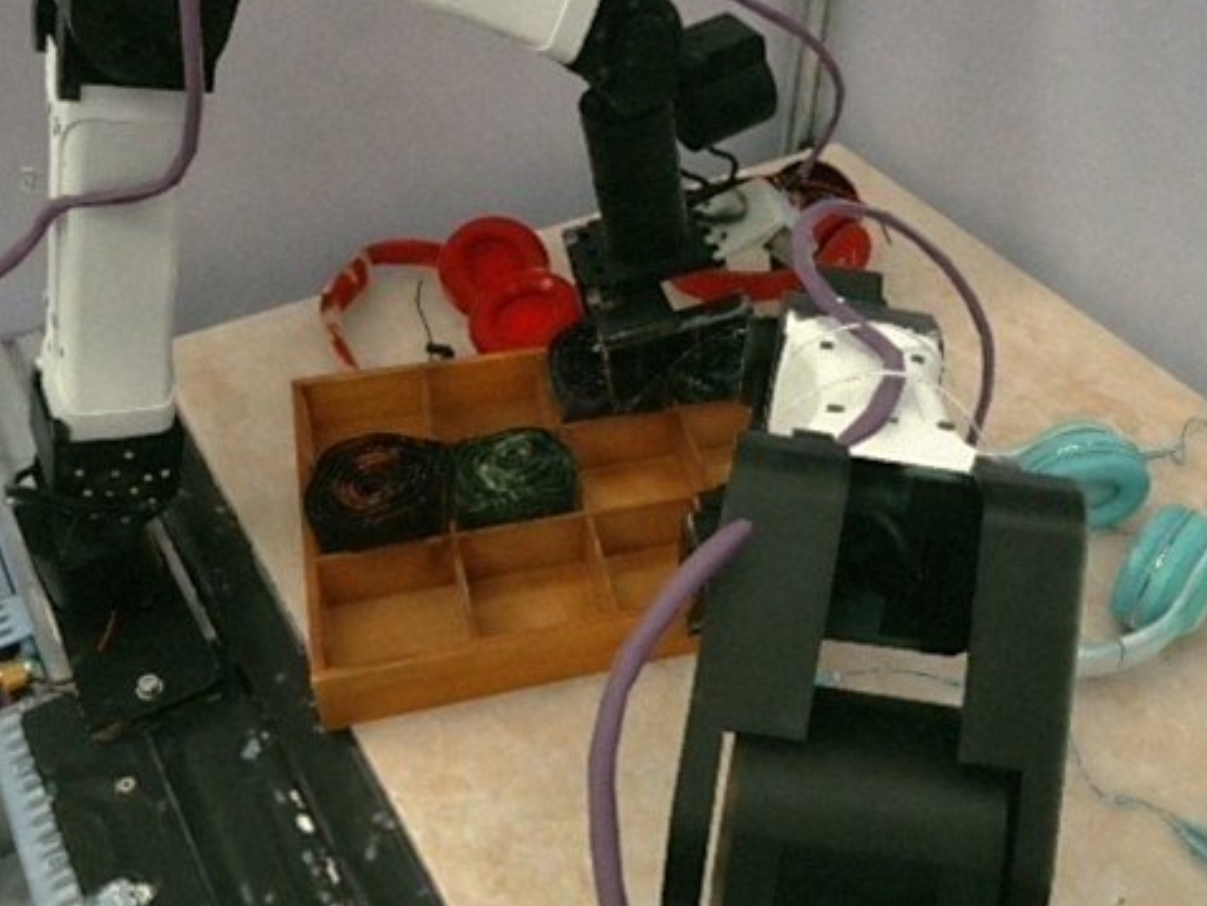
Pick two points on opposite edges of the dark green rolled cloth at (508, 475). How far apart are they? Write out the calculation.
Actual size ~ 8.2 cm
Opposite edges: (450, 486), (576, 464)
Apparent size = sqrt((576 - 450)**2 + (486 - 464)**2) = 128 px
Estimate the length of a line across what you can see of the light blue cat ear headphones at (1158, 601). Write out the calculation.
Actual size ~ 11.5 cm
Opposite edges: (1122, 670), (1204, 514)
Apparent size = sqrt((1204 - 1122)**2 + (670 - 514)**2) = 176 px
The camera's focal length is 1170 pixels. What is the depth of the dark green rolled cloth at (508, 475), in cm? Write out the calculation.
Distance = focal length * actual size / apparent size = 1170 * 8.2 / 128 = 75.0 cm
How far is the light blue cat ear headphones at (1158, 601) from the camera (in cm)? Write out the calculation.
Distance = focal length * actual size / apparent size = 1170 * 11.5 / 176 = 76.4 cm
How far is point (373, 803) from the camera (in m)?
0.651
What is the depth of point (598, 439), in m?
0.831
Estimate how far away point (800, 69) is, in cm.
122.9
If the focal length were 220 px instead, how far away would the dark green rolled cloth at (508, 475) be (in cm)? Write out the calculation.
Distance = focal length * actual size / apparent size = 220 * 8.2 / 128 = 14.1 cm
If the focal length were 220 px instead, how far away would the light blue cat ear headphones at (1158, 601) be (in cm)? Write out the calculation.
Distance = focal length * actual size / apparent size = 220 * 11.5 / 176 = 14.4 cm
